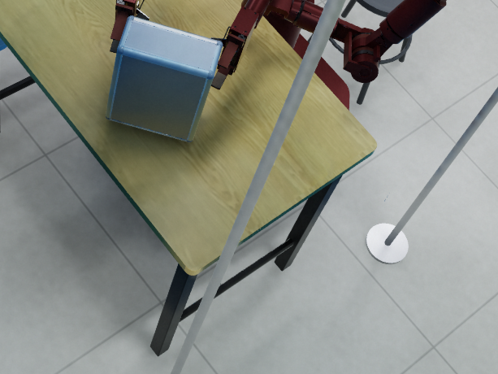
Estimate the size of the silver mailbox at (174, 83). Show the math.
Physical span ≈ 21.1 cm
Edge pixels: (114, 65), (208, 93)
Span in pixels = sqrt((208 - 114)^2 + (93 - 65)^2) = 98 px
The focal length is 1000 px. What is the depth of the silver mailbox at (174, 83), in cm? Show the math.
Depth = focal length * physical span / span in pixels = 1000 * 21.1 / 98 = 215.3 cm
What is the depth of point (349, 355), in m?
2.996
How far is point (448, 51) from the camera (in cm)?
368.6
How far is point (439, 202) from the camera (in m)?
3.343
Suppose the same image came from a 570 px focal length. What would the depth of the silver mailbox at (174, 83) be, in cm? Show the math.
Depth = focal length * physical span / span in pixels = 570 * 21.1 / 98 = 122.7 cm
